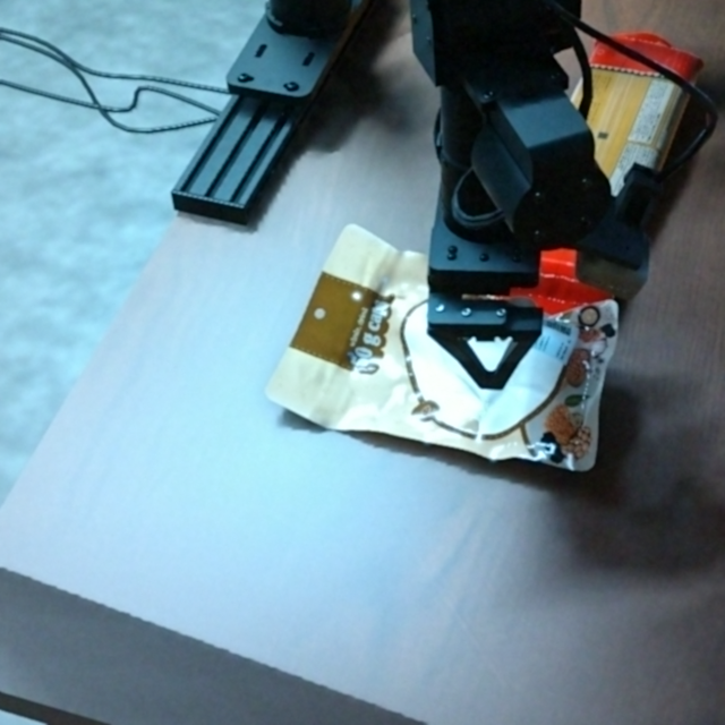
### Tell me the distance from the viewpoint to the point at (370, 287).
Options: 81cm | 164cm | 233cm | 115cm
115cm

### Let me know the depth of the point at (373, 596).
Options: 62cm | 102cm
102cm

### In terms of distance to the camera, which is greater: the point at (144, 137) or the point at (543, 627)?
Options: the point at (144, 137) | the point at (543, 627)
the point at (144, 137)

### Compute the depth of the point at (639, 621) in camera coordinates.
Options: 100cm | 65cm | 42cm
100cm

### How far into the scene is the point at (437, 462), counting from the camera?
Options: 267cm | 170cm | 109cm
109cm

